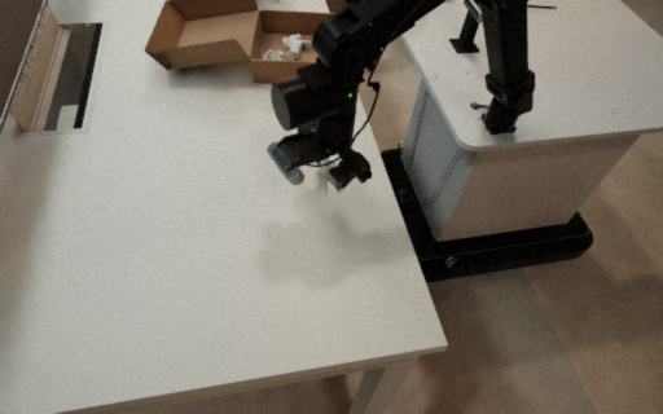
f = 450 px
[request] What's the depth to the point at (433, 233)?
[reply] About 59 in
[request] Camera-to-point at (218, 34) range?
[reply] About 40 in
[request] Can you tell me which is farther away, the point at (74, 170) or the point at (64, 289)?
[reply] The point at (74, 170)
[request] Would you say the point at (558, 74) or the point at (105, 315) is farther from the camera?
[reply] The point at (558, 74)
[request] Depth to the point at (338, 285), please.
[reply] About 27 in
[request] Length of the straight line joining the point at (64, 289) and the point at (433, 233)?
[reply] About 44 in
[request] How far does the point at (218, 34) sit from the point at (338, 285)?
[reply] About 26 in
